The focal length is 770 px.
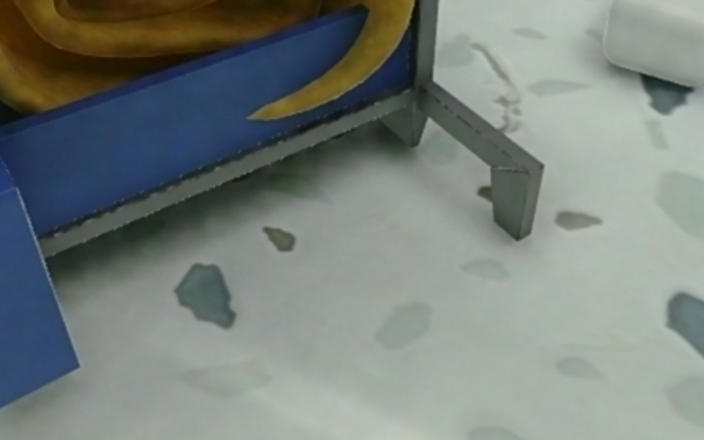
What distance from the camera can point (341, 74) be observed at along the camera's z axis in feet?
0.45

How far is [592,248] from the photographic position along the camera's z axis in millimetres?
147

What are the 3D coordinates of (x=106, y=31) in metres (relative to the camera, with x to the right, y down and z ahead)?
(-0.040, -0.031, 0.125)

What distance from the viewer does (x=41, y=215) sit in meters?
0.12

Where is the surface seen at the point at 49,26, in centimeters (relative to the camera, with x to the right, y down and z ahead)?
(-4.6, -3.0, 11.7)

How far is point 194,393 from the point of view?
127mm

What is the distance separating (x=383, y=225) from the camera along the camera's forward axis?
0.15m

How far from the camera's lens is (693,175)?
0.531ft

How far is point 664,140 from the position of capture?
0.17 meters

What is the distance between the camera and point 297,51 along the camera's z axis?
13.2 centimetres

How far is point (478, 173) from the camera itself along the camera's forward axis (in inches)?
6.40
